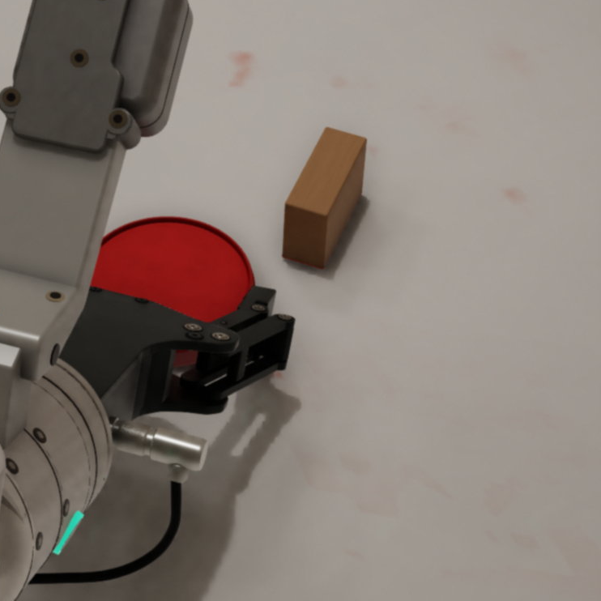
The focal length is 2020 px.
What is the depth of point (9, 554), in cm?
51.2
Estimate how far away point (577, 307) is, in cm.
74.6
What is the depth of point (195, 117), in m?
0.814
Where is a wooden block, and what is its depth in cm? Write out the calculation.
Position in the image: (317, 191)
Opposite edges: (292, 259), (355, 134)
Size in the image = sqrt((355 - 292)**2 + (259 - 134)**2) = 140 px
Real size ~ 5.3 cm
Distance = focal length * real size / size in the image = 2020 * 5.3 / 140 = 76.5 cm
